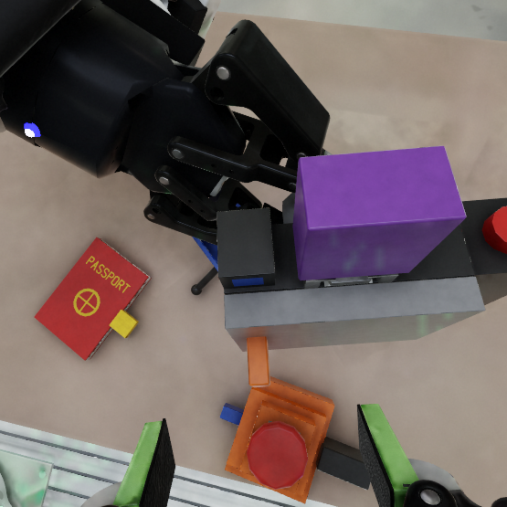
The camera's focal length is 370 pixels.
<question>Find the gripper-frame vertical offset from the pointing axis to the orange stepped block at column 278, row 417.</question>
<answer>0.147 meters down</answer>
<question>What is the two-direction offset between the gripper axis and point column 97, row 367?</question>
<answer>0.200 meters to the left; 0.144 meters down</answer>
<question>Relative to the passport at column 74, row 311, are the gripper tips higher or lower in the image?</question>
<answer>lower</answer>
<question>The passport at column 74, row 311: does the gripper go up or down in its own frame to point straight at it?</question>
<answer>down</answer>
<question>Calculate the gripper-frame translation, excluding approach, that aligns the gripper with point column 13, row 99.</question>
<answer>0.103 meters to the left; 0.128 meters up</answer>
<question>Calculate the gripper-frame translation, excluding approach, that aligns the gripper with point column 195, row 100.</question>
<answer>0.030 meters to the left; 0.128 meters up</answer>
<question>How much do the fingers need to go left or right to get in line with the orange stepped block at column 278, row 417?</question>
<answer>0.019 meters to the right</answer>
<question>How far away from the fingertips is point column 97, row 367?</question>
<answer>0.377 meters</answer>
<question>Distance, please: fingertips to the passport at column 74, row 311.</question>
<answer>0.386 meters</answer>
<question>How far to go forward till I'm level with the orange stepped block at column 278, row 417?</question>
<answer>0.196 meters</answer>
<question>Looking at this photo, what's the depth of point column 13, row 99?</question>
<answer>0.152 meters</answer>
